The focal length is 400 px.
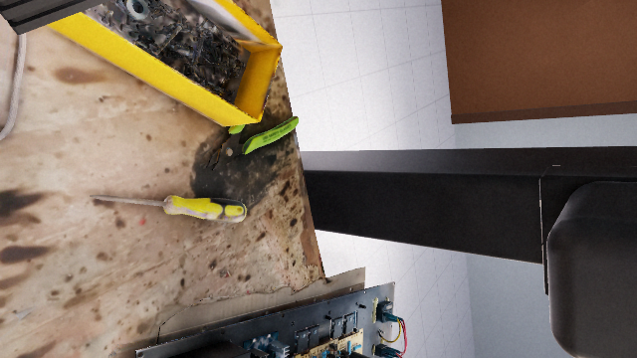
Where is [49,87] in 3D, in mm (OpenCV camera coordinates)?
(-201, -69, 299)

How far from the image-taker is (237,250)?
1.468 feet

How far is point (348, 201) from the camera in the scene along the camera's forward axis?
836 millimetres

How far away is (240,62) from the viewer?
1.343 ft

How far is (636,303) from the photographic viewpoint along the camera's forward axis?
385 millimetres

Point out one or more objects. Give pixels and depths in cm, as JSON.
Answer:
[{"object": "grey cable", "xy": [21, 62], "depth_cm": 28.1}, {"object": "yellow screwdriver", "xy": [219, 213], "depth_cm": 39.7}, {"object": "green wire cutters", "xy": [270, 136], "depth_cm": 45.3}, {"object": "yellow parts tray", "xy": [260, 38], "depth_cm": 40.1}]

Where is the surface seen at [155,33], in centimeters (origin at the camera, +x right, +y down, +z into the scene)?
(-13.9, -12.4, 34.2)

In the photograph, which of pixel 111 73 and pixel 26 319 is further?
pixel 111 73

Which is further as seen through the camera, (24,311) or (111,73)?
(111,73)

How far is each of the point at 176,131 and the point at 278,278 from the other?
0.734 ft

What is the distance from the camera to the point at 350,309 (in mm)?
582

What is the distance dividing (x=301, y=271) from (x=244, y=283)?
95 mm

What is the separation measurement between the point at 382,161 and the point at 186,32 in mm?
548

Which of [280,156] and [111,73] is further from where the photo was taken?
[280,156]

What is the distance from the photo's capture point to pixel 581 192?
485 millimetres

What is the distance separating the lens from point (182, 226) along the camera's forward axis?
392 mm

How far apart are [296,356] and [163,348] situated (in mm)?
176

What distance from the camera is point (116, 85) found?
336mm
